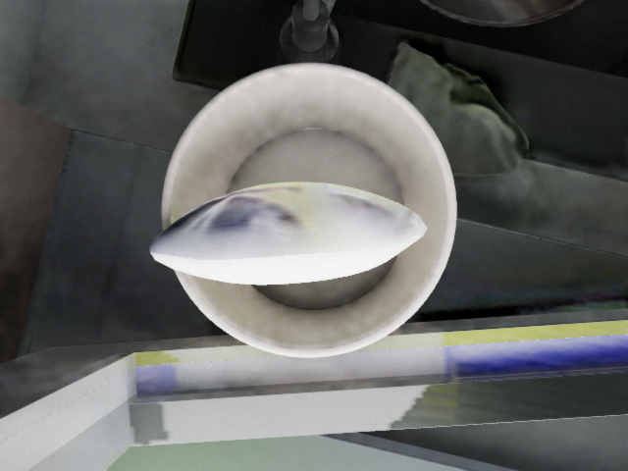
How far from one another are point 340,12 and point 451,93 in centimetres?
26.2

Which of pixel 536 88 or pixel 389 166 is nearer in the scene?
pixel 389 166

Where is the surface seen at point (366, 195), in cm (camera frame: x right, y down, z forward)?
(2.4, -1.8, 40.0)

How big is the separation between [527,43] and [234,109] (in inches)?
17.69

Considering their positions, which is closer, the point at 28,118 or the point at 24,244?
the point at 28,118

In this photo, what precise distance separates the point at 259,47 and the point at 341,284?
186 mm

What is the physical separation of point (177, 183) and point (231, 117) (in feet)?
0.149

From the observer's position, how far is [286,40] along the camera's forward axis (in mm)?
579

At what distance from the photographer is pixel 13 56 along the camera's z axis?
21.96 inches

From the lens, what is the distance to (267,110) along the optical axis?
0.449m

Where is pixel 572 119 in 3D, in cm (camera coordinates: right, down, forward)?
(17.2, -7.7, 58.1)

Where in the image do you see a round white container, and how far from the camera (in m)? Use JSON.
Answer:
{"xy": [312, 193], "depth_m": 0.391}

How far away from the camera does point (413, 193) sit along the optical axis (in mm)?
469

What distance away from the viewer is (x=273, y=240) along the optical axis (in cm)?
37.6

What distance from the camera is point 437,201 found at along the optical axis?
0.421 meters

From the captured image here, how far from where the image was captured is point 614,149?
58.0cm

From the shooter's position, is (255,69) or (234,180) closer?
(234,180)

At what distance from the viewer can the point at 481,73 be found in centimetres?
58.3
